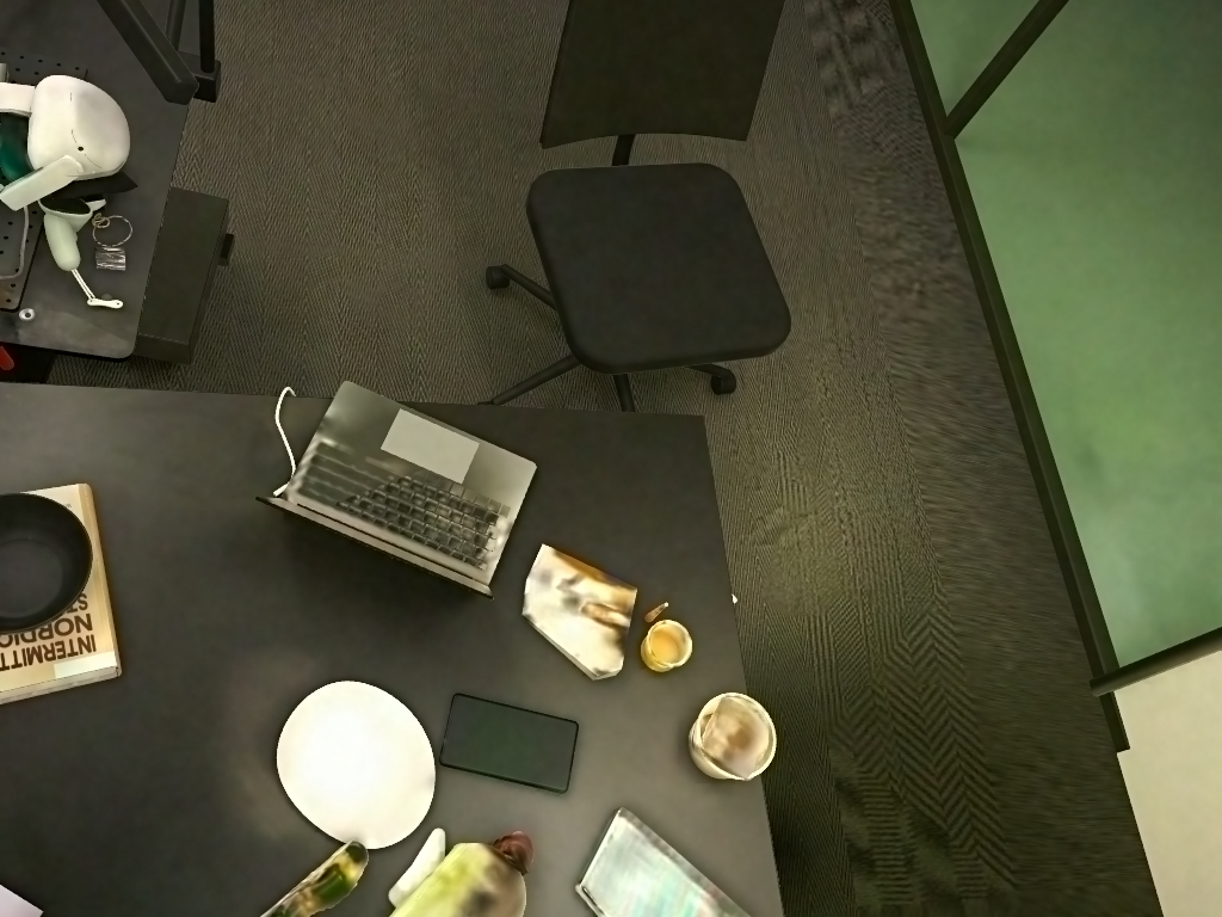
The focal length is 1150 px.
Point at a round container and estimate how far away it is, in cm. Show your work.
Pixel: (726, 721)
Endpoints: (714, 777), (753, 699)
Size in pixels = √((753 − 714)² + (777 − 699)²) = 87 px
True size ≈ 11.7 cm
Distance = focal length × true size / size in pixels = 1150 × 11.7 / 87 = 154.7 cm
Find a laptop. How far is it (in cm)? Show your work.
Pixel: (424, 509)
Endpoints: (309, 443), (511, 529)
Size in pixels = √((511 − 309)² + (529 − 443)²) = 220 px
True size ≈ 30.5 cm
Distance = focal length × true size / size in pixels = 1150 × 30.5 / 220 = 159.4 cm
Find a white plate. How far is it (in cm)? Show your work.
Pixel: (368, 736)
Endpoints: (298, 704), (418, 824)
Size in pixels = √((418 − 298)² + (824 − 704)²) = 170 px
True size ≈ 21.2 cm
Distance = focal length × true size / size in pixels = 1150 × 21.2 / 170 = 143.4 cm
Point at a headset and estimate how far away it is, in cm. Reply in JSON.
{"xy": [50, 148], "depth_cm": 146.6}
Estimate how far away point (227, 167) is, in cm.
263.5
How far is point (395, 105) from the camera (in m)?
2.859
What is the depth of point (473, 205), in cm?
279.5
